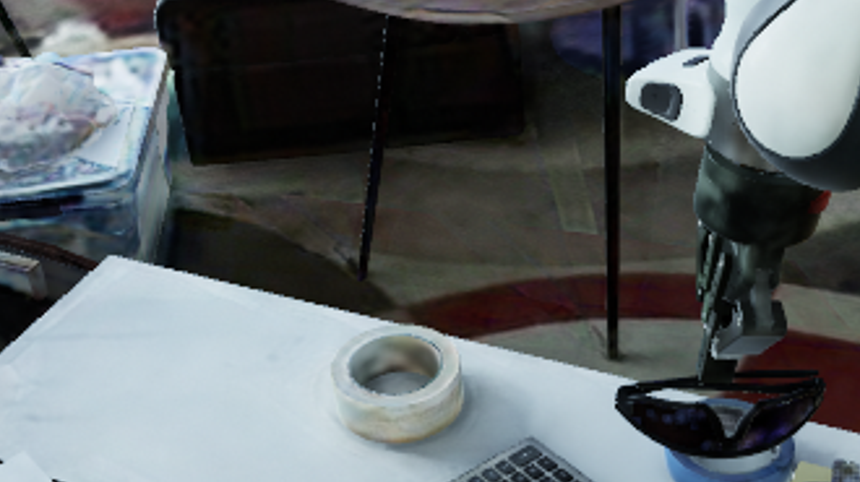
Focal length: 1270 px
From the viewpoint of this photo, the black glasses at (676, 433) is 84 cm away.
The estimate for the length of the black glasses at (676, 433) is 12 cm.
